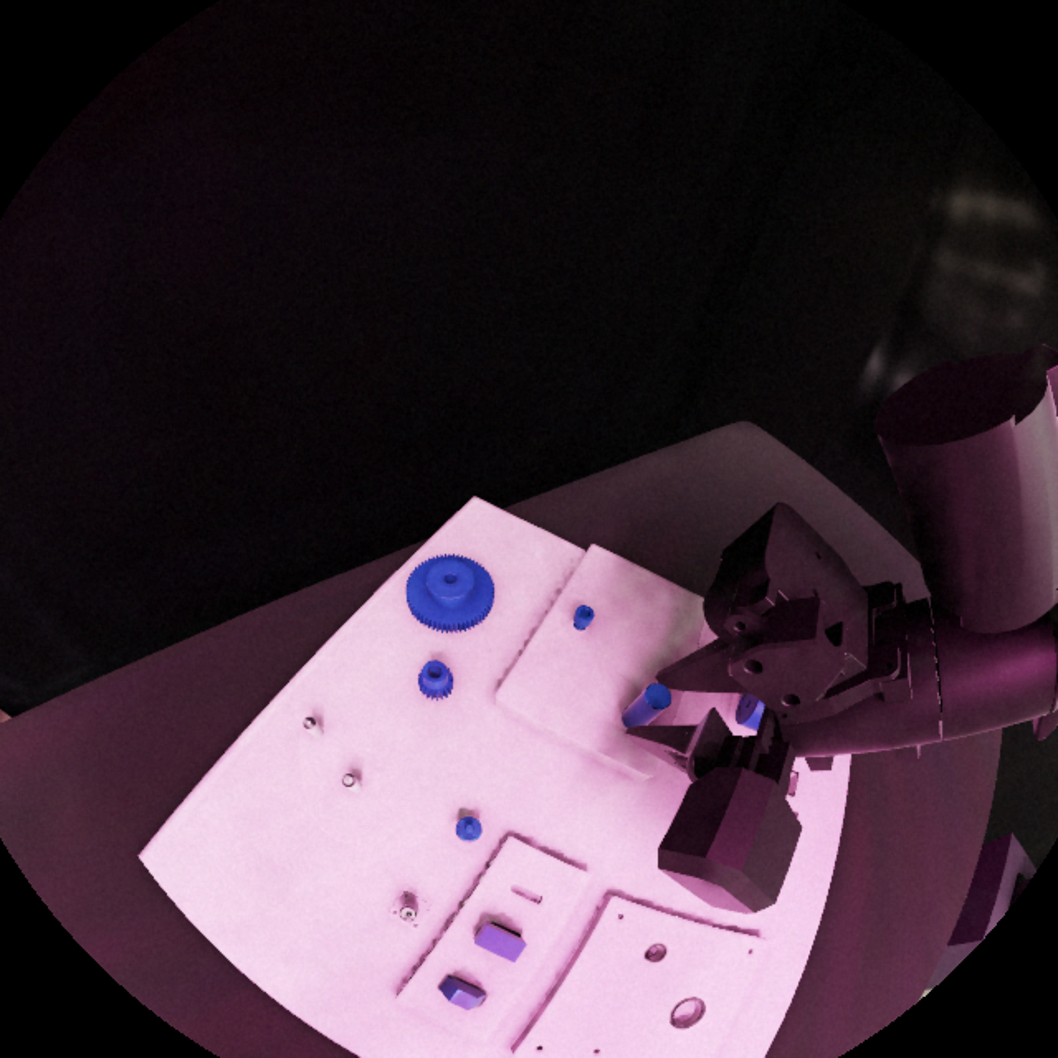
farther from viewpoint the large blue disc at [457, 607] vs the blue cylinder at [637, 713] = The large blue disc
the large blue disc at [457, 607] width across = 6.1 centimetres
